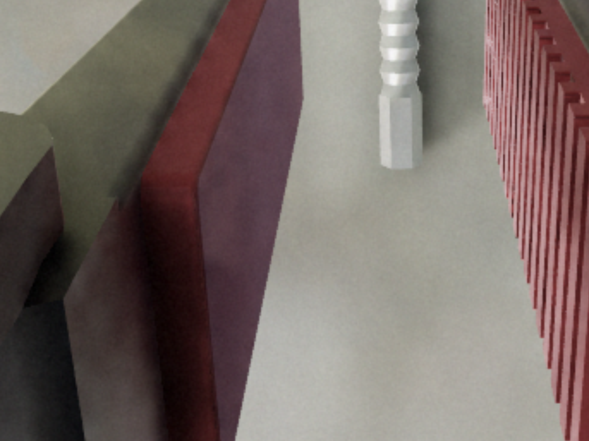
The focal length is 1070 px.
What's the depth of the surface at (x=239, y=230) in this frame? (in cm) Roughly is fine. 7
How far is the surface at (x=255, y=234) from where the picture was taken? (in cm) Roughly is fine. 8
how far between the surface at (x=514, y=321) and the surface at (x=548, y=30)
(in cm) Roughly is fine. 9
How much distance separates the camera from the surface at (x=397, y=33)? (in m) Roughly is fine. 0.14
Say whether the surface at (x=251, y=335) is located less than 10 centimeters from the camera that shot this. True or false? true
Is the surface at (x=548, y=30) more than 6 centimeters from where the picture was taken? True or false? true
